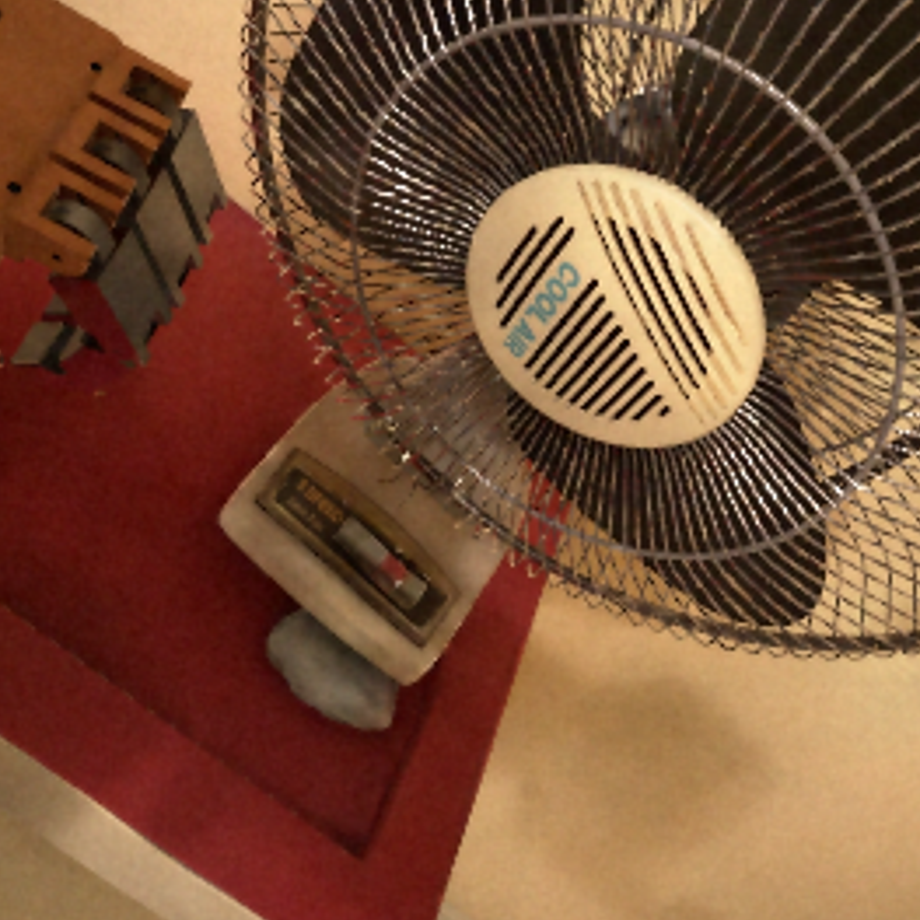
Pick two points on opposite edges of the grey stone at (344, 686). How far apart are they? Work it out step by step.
Real span ~ 9.3 cm
Endpoints: (273, 631), (391, 723)
Apparent span = sqrt((391 - 273)**2 + (723 - 631)**2) = 150 px
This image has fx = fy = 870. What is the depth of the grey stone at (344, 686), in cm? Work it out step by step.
Distance = focal length * real span / apparent span = 870 * 9.3 / 150 = 53.9 cm
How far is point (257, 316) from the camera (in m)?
0.704
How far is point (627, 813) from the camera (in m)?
1.055
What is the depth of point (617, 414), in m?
0.354
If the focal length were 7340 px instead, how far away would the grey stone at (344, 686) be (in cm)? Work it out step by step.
Distance = focal length * real span / apparent span = 7340 * 9.3 / 150 = 455.1 cm
